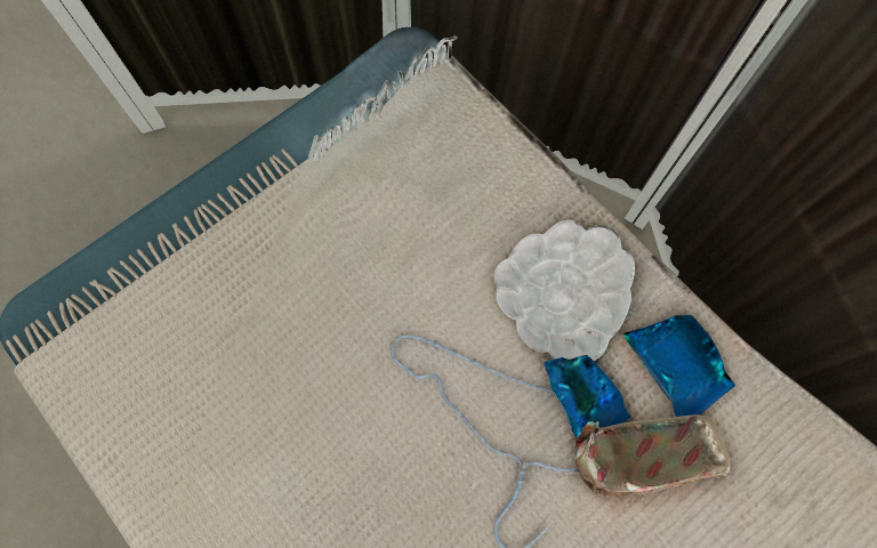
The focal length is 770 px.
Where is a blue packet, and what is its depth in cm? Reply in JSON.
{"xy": [703, 373], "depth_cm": 90.9}
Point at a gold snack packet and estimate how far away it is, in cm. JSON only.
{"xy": [636, 467], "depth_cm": 85.7}
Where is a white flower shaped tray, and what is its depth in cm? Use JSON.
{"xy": [556, 292], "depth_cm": 95.1}
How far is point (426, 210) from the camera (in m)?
0.982
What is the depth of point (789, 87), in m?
1.055
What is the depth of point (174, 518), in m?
0.868
